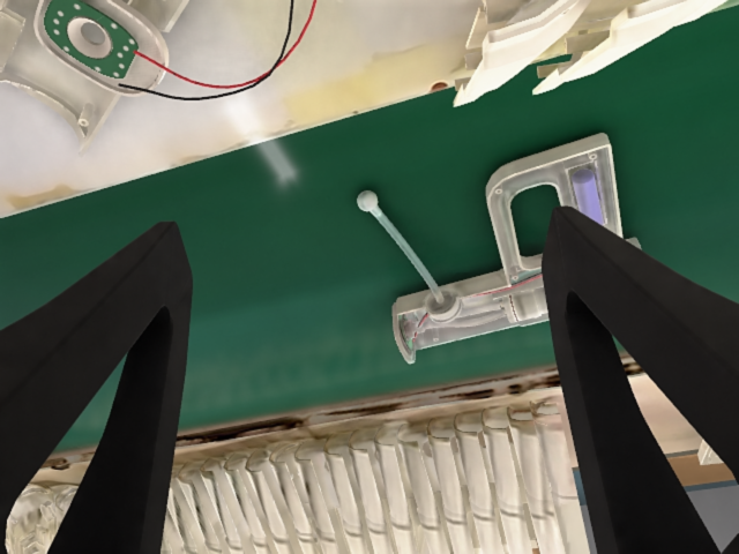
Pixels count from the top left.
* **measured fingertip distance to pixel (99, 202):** 401 millimeters.
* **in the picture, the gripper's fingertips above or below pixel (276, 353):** Above.
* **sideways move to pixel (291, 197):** 47 millimeters left.
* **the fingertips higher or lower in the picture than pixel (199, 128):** Lower.
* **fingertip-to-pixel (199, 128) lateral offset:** 90 millimeters left.
